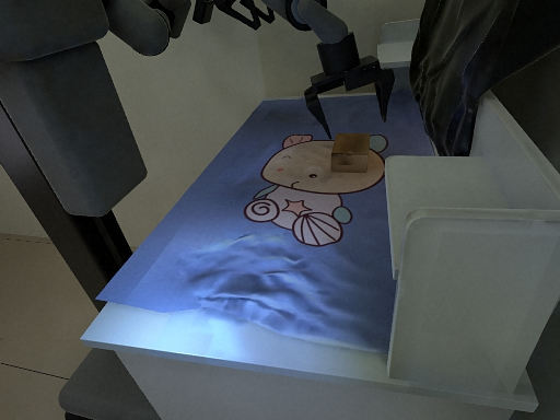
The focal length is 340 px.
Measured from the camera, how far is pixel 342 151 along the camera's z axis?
0.582m

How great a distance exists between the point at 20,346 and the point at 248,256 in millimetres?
1314

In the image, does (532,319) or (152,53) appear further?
(152,53)

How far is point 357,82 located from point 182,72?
0.752 meters

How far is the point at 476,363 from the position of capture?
267 mm

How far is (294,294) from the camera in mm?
378

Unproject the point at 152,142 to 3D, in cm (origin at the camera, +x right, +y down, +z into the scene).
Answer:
(-47.7, -25.2, 126.5)

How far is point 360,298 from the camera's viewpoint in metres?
0.369

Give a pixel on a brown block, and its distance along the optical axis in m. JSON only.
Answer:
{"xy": [351, 154], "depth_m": 0.569}

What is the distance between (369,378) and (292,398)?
0.385 feet

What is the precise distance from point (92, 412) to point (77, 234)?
0.481 meters

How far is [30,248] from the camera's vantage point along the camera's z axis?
5.746ft

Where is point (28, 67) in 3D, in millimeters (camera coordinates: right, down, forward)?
(-357, -203, 481)

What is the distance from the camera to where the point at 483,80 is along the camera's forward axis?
0.342 meters

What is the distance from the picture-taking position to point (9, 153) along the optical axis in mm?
635

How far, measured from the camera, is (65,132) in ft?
1.774

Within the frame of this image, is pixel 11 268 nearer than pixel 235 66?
No

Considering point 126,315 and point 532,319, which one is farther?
point 126,315
